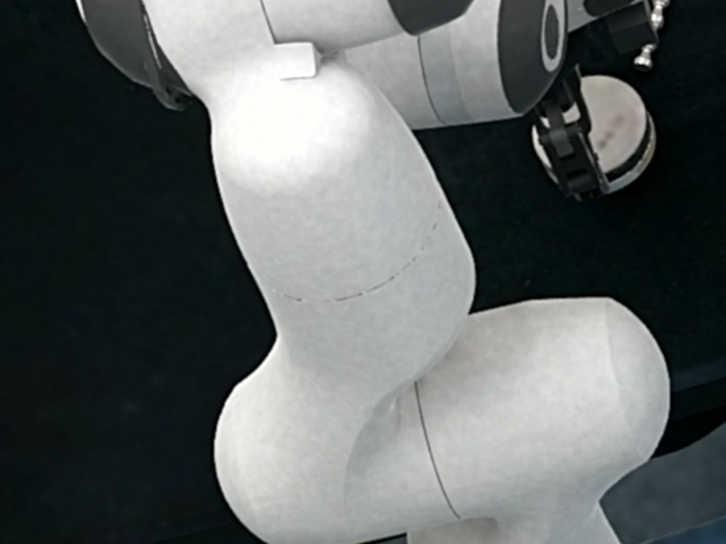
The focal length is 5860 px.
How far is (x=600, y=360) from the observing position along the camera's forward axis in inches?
125.91

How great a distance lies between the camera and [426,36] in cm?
340.6

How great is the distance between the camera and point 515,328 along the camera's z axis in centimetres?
321.6

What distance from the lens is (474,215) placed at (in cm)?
372.2

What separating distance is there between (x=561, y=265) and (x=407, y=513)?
1.587 ft

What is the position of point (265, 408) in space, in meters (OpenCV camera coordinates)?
(-0.054, 0.075, 3.219)

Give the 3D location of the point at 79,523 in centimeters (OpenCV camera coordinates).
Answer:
(-17.9, 15.9, 369.3)

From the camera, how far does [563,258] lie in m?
3.687

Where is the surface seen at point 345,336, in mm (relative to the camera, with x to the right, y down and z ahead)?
(-9, 34, 3106)

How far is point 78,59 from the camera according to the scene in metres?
3.868

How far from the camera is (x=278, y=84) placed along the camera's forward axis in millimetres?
3034

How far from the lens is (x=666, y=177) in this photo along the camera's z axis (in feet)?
12.124

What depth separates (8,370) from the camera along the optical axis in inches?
148.19
